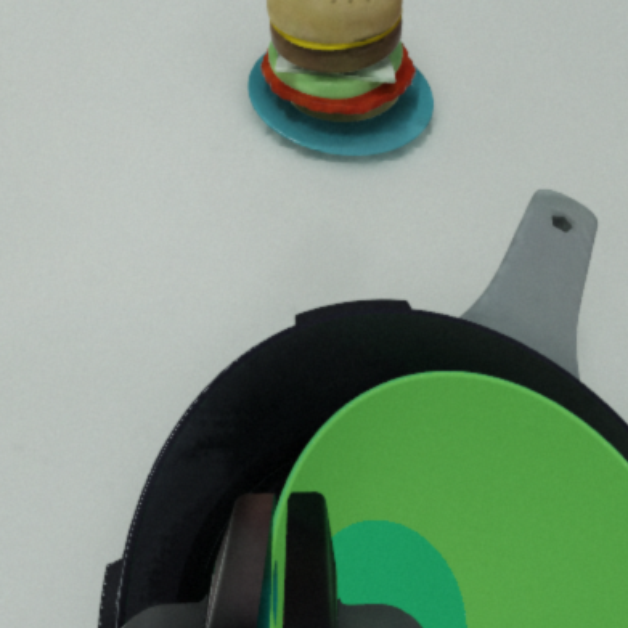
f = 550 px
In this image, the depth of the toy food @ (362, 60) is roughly 247 mm.
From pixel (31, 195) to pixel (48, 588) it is 159 mm.
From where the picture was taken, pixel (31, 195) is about 243 mm away.
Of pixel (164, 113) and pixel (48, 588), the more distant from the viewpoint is pixel (164, 113).
